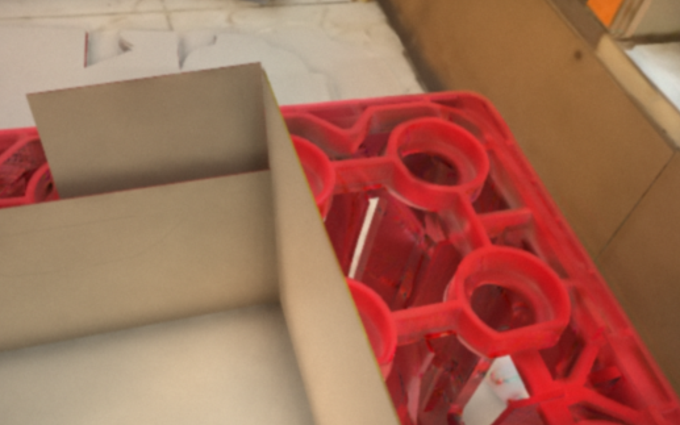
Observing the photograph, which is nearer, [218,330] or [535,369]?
[218,330]

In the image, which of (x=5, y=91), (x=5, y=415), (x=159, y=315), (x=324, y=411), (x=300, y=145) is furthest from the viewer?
(x=5, y=91)

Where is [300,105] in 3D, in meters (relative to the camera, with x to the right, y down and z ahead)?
(-0.017, -0.046, 0.311)

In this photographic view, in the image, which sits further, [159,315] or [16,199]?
[16,199]

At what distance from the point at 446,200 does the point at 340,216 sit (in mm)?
52

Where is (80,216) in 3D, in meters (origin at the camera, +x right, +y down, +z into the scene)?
(-0.063, 0.001, 0.175)

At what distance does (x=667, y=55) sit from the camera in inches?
17.10

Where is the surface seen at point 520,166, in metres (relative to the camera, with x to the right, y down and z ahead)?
(0.075, -0.019, 0.304)

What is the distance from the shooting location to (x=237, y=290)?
0.684ft

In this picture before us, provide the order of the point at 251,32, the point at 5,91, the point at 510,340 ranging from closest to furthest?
the point at 510,340
the point at 5,91
the point at 251,32

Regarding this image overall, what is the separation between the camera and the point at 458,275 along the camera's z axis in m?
0.252

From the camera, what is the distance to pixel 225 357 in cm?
20.1

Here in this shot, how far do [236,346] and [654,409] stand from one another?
134 mm

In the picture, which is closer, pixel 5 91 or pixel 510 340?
pixel 510 340

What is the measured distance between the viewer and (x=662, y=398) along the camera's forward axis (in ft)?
0.811

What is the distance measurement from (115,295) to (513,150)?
0.622 ft

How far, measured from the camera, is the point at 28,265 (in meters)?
0.181

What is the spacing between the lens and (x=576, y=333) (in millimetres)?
259

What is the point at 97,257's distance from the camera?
0.609 feet

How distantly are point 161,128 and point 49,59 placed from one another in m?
0.467

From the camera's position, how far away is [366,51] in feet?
2.214

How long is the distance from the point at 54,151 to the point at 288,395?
3.35 inches

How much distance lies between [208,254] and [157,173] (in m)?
0.029
